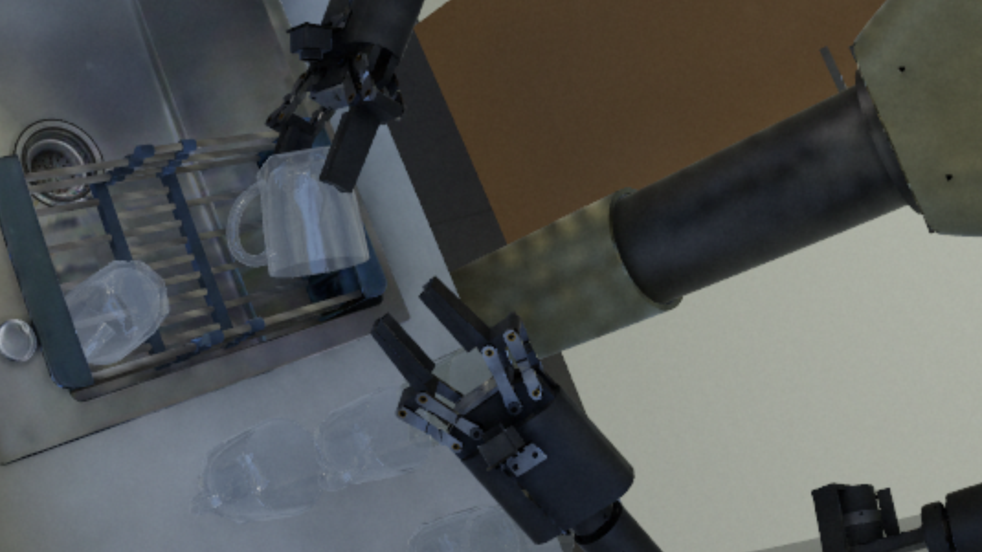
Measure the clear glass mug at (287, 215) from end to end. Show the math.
Physical size ≈ 9.6 cm
Edges: (226, 228), (357, 202)
Size in pixels = √((357 − 226)² + (228 − 202)²) = 134 px
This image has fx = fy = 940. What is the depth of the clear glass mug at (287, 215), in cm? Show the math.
Depth = focal length × physical size / size in pixels = 940 × 9.6 / 134 = 67.3 cm
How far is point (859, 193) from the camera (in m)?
0.856
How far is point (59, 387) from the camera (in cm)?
68.0
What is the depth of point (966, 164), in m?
0.744
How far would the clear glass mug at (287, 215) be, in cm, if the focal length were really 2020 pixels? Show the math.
Depth = focal length × physical size / size in pixels = 2020 × 9.6 / 134 = 144.7 cm
